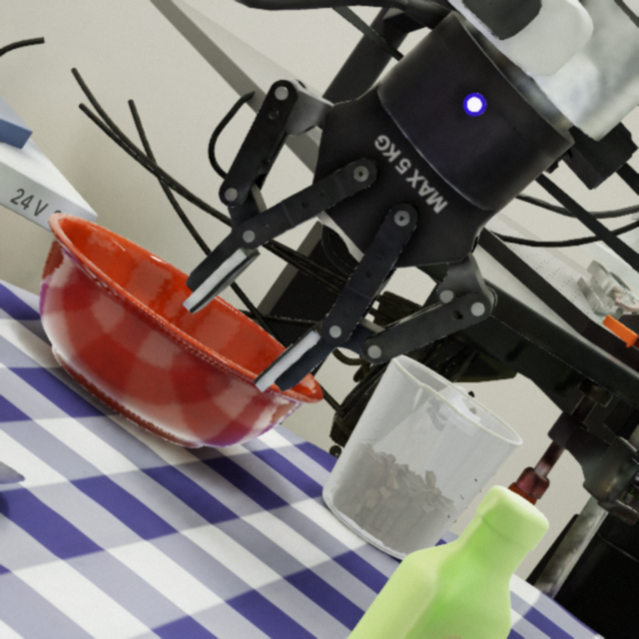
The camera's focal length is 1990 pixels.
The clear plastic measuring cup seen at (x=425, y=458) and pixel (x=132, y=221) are 1.33 metres apart.
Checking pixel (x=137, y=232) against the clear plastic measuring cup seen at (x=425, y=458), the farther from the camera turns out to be pixel (x=137, y=232).
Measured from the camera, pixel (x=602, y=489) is 1.21 metres away.
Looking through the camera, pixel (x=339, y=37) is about 2.33 metres away.
